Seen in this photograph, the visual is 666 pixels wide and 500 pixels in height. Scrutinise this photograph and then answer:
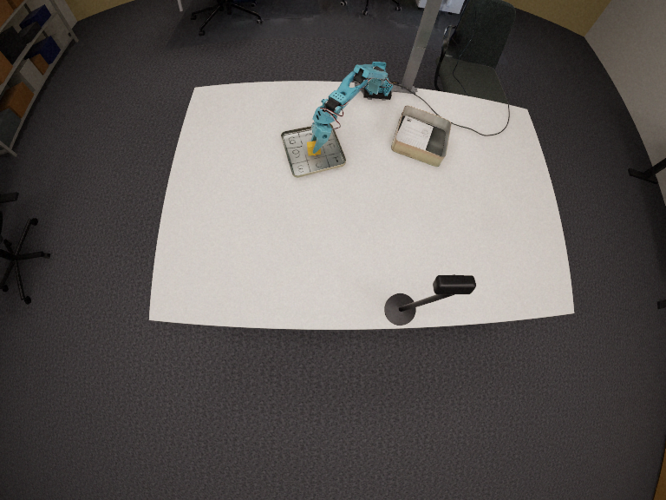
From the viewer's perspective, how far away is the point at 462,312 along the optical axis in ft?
2.770

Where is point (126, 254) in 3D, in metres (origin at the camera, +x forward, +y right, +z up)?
(1.572, -1.231, -0.028)

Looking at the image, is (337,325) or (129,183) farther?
(129,183)

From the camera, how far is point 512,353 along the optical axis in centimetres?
153.1

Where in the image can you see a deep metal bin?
[434, 121]

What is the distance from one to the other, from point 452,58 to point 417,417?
2.058 m

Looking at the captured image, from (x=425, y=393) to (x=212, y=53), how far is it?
280.0 cm

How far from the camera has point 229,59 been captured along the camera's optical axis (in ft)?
6.585

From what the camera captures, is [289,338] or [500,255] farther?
[289,338]

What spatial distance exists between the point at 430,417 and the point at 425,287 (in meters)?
0.993

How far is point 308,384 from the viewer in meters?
1.452

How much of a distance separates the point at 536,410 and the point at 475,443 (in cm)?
45.5

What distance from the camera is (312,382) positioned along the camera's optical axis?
145.6cm

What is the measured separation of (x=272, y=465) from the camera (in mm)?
1321

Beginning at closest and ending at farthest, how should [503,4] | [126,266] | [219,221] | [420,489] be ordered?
[219,221]
[503,4]
[420,489]
[126,266]

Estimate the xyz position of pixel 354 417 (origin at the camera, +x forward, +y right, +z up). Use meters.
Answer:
(1.415, 0.107, -0.848)

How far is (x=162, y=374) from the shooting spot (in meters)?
1.411

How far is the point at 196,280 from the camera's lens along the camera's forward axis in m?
0.830
